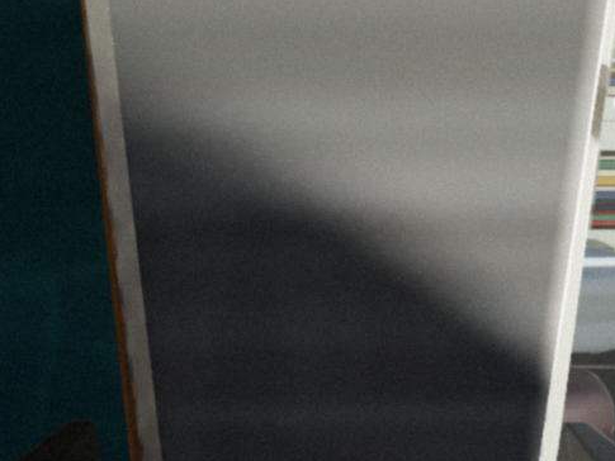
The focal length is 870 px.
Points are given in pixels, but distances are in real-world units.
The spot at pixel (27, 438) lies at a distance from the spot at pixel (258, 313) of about 0.947 m.
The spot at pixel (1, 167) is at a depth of 0.790 m.
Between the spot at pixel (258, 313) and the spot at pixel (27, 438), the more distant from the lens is the spot at pixel (27, 438).
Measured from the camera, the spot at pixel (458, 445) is 0.049 m away.
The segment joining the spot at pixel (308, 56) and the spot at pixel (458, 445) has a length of 0.024 m.
